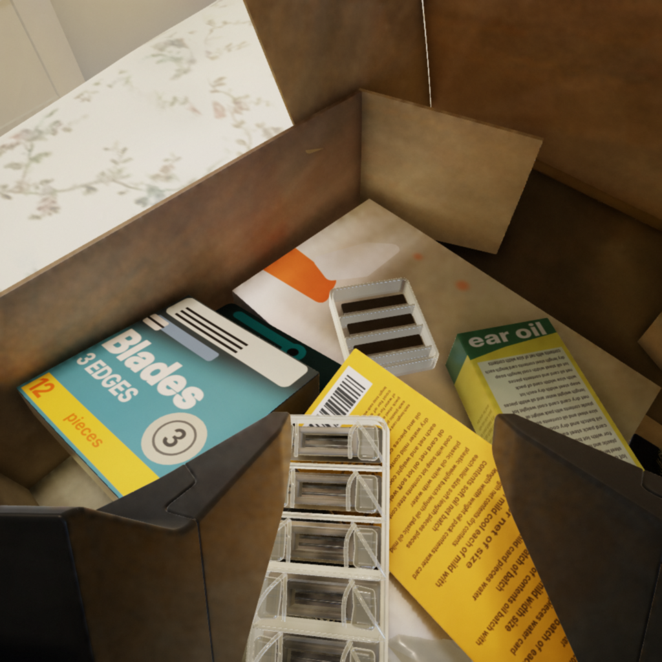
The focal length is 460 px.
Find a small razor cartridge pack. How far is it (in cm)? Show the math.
Pixel: (383, 344)
Opposite edges: (338, 338), (425, 320)
Span in the image = √((425 − 338)² + (338 − 320)²) = 89 px
Real span ≈ 4.5 cm
Depth = focal length × real span / span in the image = 460 × 4.5 / 89 = 23.3 cm
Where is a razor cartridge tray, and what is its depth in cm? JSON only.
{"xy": [277, 596], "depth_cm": 13.0}
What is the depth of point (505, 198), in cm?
25.1
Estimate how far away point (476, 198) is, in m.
0.260
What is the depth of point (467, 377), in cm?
20.3
